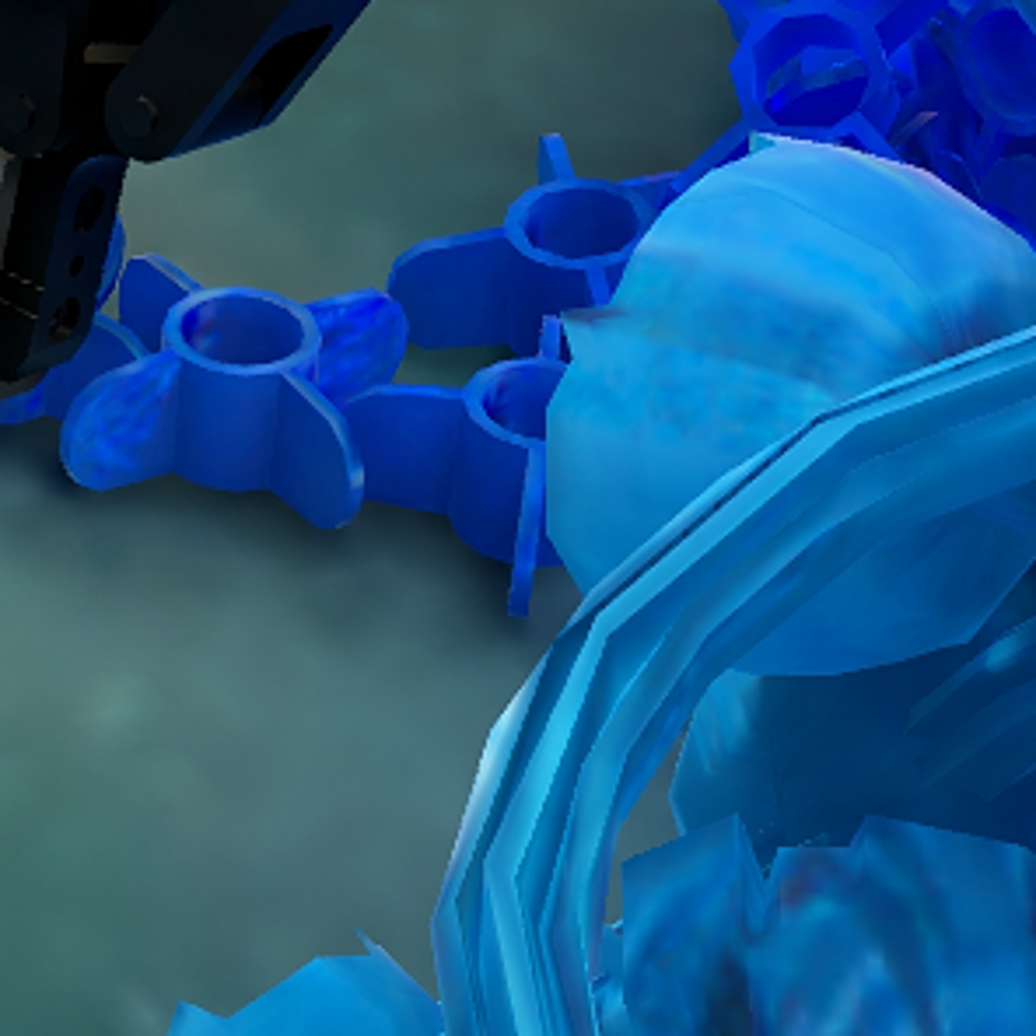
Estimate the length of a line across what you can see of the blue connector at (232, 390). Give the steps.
True size ≈ 2.9 cm
Edges: (215, 489), (250, 287)
Size in the image = √((250 - 215)² + (489 - 287)²) = 205 px
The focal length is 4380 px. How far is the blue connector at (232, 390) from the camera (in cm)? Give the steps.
Distance from the camera = focal length × true size / size in the image = 4380 × 2.9 / 205 = 62.0 cm
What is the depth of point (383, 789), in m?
0.555
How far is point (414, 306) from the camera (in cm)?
63.0
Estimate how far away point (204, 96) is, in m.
0.541
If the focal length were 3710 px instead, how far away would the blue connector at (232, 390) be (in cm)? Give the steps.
Distance from the camera = focal length × true size / size in the image = 3710 × 2.9 / 205 = 52.5 cm
